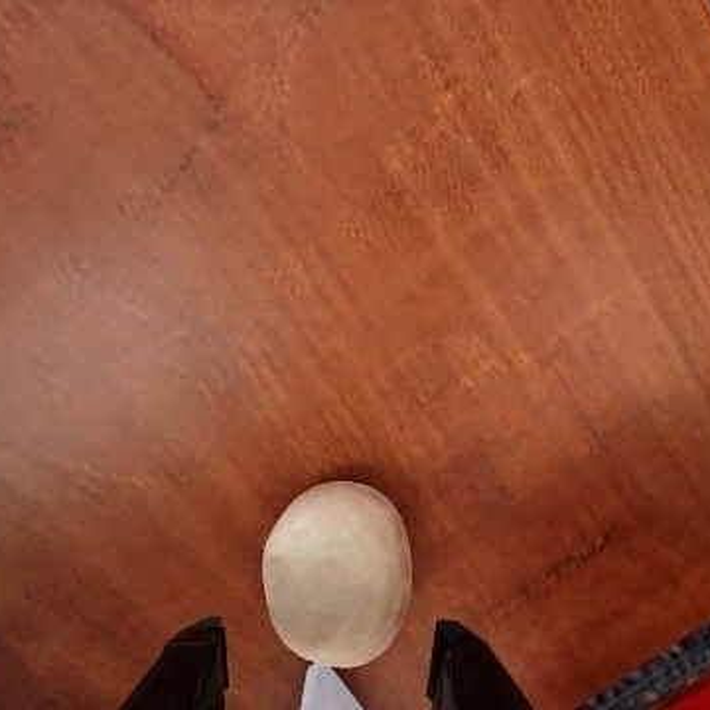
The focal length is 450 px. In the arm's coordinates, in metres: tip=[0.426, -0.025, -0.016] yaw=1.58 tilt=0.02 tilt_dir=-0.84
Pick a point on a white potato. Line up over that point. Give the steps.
White potato: pixel (322, 614)
Going straight down, the gripper lands at: (333, 616)
Offset right in the picture ≈ -0.003 m
Offset up in the picture ≈ 0.001 m
Picture right, in the arm's axes = (cos(yaw), sin(yaw)) = (cos(1.58), sin(1.58)) = (-0.009, 1.000)
Picture up, in the arm's axes = (-sin(yaw), cos(yaw)) = (-1.000, -0.009)
Move = offset right × picture right + offset up × picture up = -0.003 × (-0.009, 1.000) + 0.001 × (-1.000, -0.009) = (-0.001, -0.003) m
New position = tip + move = (0.426, -0.025) + (-0.001, -0.003) = (0.425, -0.028) m
Length of the move = √((-0.001)² + (-0.003)²) = 0.003 m
Lined up already (within 0.02 m)? 0.003 < 0.02, so yes
